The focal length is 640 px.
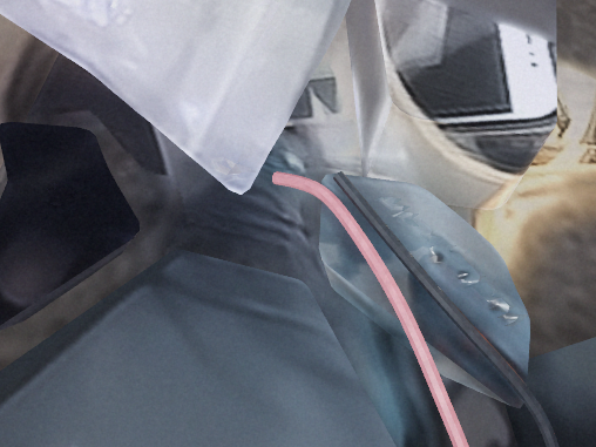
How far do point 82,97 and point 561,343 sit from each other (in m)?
0.17

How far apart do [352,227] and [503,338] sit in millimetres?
42

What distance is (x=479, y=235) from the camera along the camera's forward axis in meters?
0.15

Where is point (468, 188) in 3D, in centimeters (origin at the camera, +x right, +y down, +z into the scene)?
(5.4, -1.1, 19.9)

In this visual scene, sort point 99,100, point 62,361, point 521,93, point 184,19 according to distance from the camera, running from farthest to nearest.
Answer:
point 99,100 > point 521,93 > point 184,19 > point 62,361

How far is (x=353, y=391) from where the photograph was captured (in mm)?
120

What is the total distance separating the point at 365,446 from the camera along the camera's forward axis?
0.11 m

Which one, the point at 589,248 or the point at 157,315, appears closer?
the point at 157,315

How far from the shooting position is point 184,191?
7.67 inches

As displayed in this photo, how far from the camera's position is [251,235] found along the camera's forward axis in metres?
0.19

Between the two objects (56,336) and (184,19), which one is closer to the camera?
(56,336)

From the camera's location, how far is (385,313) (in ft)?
0.47

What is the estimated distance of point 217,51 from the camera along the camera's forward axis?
142 millimetres

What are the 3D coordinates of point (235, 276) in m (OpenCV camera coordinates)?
(-0.013, 0.011, 0.131)

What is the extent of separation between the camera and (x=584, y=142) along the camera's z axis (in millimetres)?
234

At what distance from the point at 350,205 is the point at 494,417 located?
0.226 feet

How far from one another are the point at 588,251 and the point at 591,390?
7.8 centimetres

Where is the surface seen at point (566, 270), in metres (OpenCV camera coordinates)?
(0.084, 0.015, 0.197)

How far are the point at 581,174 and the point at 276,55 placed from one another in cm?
13.4

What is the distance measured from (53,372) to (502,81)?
148mm

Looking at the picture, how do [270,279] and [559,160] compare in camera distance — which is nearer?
[270,279]

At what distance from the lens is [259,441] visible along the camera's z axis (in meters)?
0.11

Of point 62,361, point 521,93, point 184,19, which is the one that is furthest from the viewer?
point 521,93
